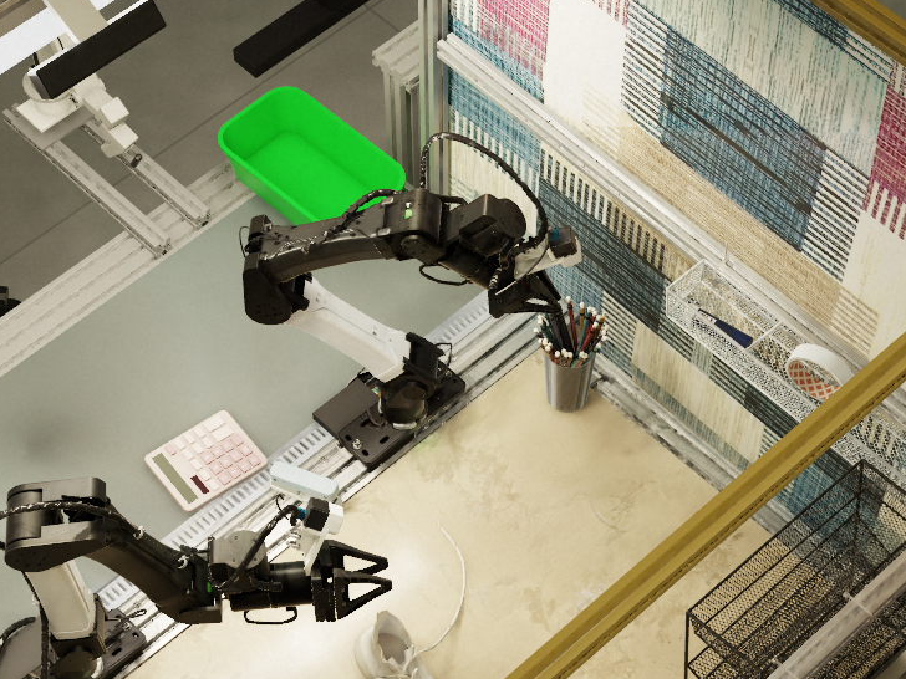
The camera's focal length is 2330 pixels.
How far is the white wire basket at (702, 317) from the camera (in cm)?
305.0
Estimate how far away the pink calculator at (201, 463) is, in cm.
343.5
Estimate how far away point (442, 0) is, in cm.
322.8
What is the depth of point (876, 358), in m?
2.285
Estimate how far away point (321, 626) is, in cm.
322.9
